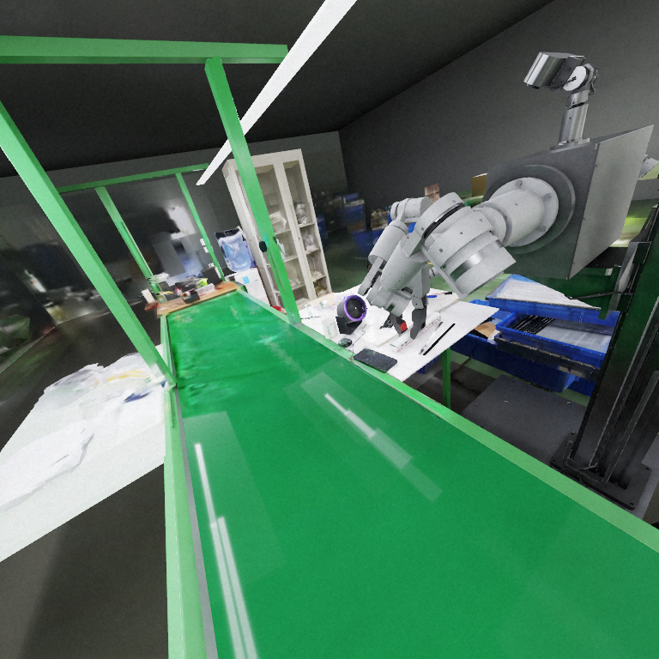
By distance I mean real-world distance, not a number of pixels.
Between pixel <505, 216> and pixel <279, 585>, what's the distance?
0.766 m
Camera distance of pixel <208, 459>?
0.737 m
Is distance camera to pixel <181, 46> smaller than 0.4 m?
Nope
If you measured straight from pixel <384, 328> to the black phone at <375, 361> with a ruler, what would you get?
0.237 m
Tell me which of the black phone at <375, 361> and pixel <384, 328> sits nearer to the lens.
The black phone at <375, 361>
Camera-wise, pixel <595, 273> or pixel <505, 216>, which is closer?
Pixel <505, 216>
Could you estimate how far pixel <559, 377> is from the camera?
1.118 m
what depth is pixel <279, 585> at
0.454 m
